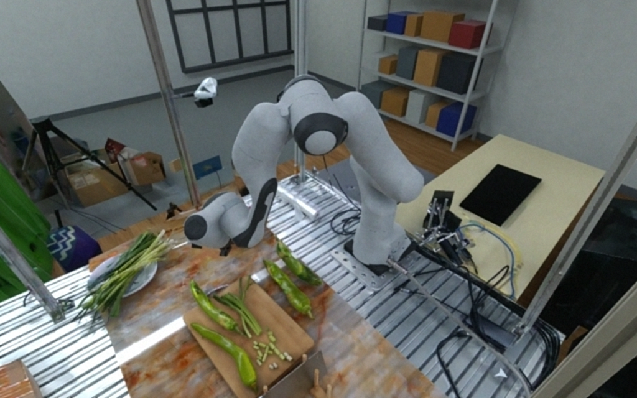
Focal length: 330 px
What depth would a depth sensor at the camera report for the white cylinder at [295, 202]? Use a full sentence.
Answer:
The distance from the camera to the white cylinder at [295, 202] comes out to 141.3 cm.
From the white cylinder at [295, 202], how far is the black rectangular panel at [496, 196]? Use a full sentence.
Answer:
The white cylinder at [295, 202] and the black rectangular panel at [496, 196] sit about 93.2 cm from each other.
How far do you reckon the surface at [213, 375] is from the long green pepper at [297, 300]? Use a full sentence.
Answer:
The vector from the surface at [213, 375] to the long green pepper at [297, 300] has a length of 29.8 cm.
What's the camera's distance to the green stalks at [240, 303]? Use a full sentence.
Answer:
Relative to the camera, the green stalks at [240, 303] sit at a depth of 99.7 cm.
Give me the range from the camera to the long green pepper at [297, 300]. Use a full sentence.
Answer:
The long green pepper at [297, 300] appears at a camera distance of 101.0 cm.
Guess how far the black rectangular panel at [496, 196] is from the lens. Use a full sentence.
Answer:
Judging by eye, the black rectangular panel at [496, 196] is 153.9 cm from the camera.
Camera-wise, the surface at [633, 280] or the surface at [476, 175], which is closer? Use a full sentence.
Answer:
Of the surface at [633, 280] and the surface at [476, 175], the lower depth value goes to the surface at [633, 280].
